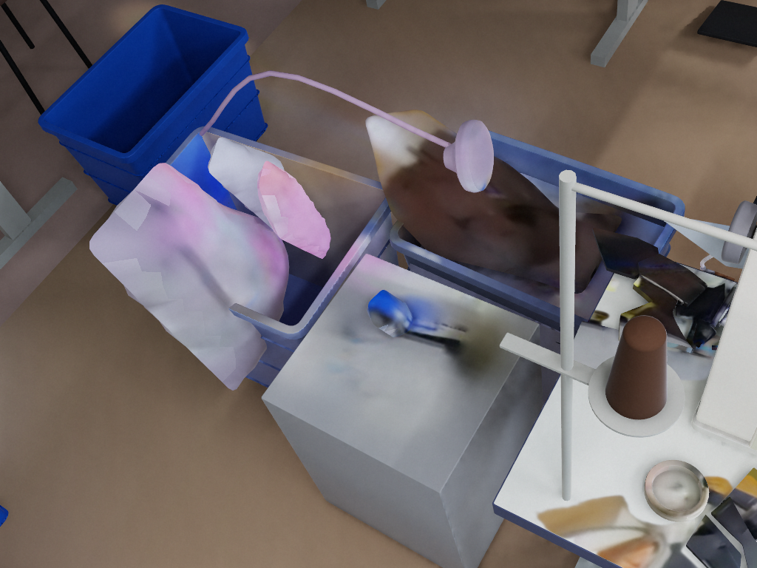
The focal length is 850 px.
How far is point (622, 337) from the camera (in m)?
0.816
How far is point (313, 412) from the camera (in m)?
1.625
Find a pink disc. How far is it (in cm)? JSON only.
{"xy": [477, 148], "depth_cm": 156.4}
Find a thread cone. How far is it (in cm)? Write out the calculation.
Pixel: (644, 380)
Opposite edges: (611, 367), (667, 367)
Span in pixels = 667 − 611 = 56 px
Actual span ≈ 5.5 cm
Depth = focal length × actual span / span in pixels = 850 × 5.5 / 56 = 83.5 cm
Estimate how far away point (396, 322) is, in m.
1.665
